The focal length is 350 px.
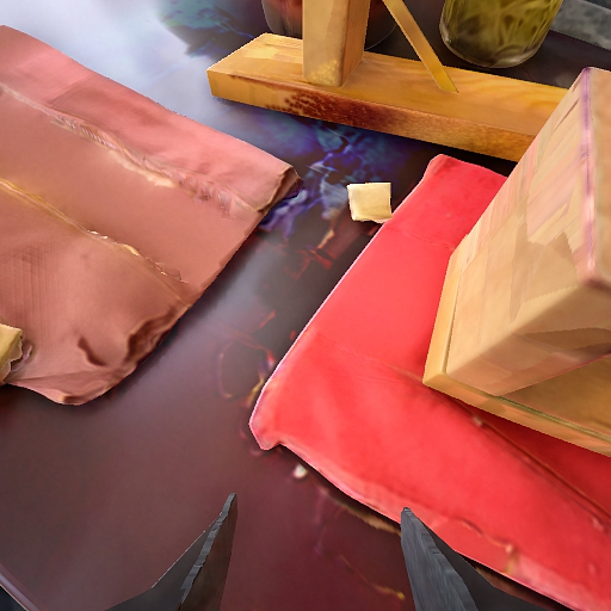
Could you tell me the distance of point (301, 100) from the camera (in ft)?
0.624

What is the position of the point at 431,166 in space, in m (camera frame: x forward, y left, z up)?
(0.174, -0.063, 0.069)

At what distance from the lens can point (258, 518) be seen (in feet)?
0.371

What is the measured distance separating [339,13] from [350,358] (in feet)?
0.504

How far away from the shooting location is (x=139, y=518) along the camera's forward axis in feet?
0.369

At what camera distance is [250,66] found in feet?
0.638

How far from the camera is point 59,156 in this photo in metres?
0.178

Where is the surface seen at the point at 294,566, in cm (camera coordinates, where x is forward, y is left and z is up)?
(10.8, 0.4, -8.0)

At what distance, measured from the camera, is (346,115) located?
0.620ft

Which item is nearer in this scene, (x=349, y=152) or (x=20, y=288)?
(x=20, y=288)

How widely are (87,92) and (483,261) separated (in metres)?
0.227

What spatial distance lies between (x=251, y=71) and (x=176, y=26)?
0.096 m

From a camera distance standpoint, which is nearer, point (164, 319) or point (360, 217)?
point (164, 319)

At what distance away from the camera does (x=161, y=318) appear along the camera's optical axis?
0.135 m

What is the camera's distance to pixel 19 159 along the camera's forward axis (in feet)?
0.579

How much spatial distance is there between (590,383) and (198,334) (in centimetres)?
13.7
